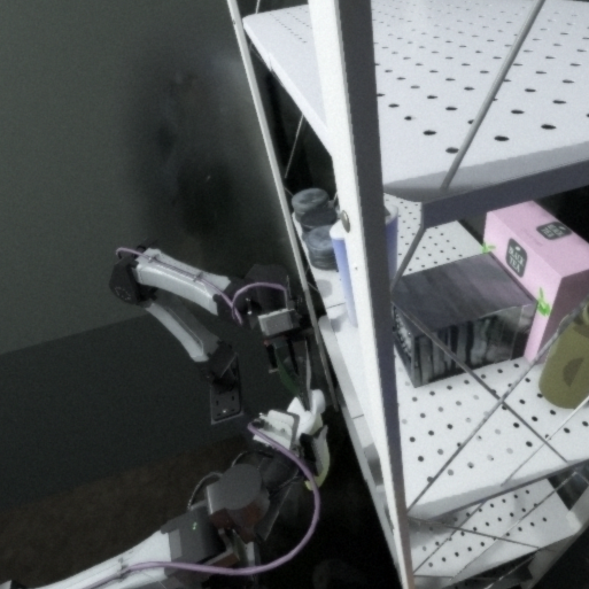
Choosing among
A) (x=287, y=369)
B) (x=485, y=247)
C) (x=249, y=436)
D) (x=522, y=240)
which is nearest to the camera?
(x=522, y=240)

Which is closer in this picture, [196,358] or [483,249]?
[483,249]

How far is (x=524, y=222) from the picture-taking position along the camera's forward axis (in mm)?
476

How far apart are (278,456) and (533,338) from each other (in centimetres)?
40.7

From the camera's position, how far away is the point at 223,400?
40.24 inches

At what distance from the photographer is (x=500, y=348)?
19.87 inches

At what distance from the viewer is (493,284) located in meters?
0.491

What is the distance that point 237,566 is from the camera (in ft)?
2.046

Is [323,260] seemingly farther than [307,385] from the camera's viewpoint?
Yes

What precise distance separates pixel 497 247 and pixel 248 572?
53.1cm

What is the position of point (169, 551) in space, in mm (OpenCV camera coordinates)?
(-157, 331, 530)

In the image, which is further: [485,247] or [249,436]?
[249,436]

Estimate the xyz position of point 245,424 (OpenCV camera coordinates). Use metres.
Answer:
(-0.136, 0.376, 1.160)

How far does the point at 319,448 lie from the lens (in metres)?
0.634

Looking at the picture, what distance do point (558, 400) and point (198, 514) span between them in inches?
19.81

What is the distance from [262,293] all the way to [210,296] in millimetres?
122

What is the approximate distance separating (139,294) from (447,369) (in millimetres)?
616

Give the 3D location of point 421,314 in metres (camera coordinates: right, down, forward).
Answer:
(0.165, 0.025, 0.482)

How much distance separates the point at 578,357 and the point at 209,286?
594 millimetres

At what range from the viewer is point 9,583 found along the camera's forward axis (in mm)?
530

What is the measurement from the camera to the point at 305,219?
81.8 centimetres

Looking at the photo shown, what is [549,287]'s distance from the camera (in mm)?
422

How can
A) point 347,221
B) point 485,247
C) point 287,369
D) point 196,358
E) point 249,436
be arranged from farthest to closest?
point 249,436 > point 196,358 > point 287,369 > point 485,247 > point 347,221
